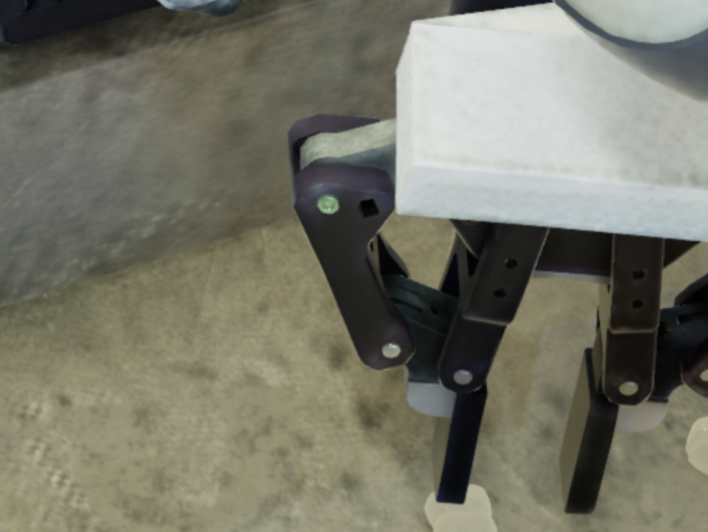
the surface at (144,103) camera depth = 1.4 meters
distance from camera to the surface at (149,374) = 1.4 meters
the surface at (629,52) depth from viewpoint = 1.0 meters
